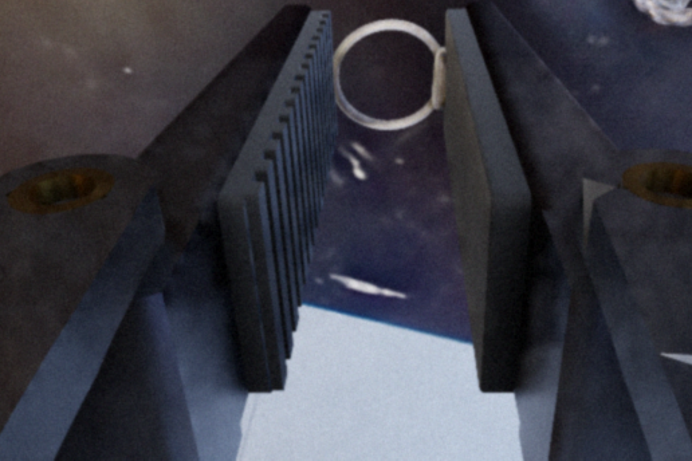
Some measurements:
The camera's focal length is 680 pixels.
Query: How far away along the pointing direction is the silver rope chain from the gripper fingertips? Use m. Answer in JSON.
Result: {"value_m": 0.025}
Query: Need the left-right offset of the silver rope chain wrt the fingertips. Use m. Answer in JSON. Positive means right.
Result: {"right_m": 0.052}
